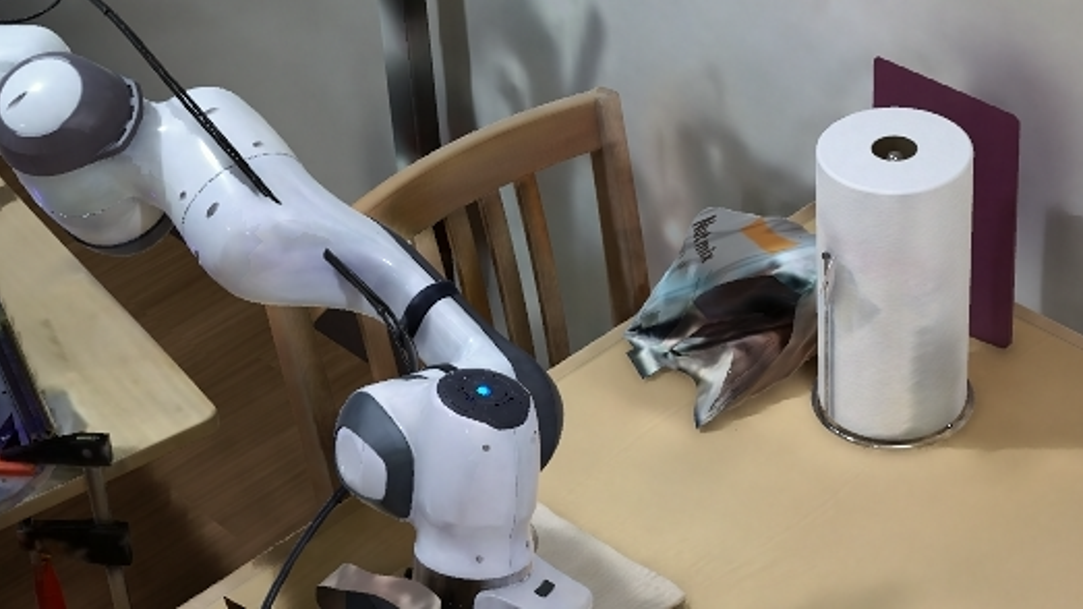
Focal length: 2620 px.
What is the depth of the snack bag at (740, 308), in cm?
253.6
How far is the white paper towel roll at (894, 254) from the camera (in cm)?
245.5
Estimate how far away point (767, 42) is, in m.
2.858
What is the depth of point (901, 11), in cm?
268.0
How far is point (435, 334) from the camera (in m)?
2.046
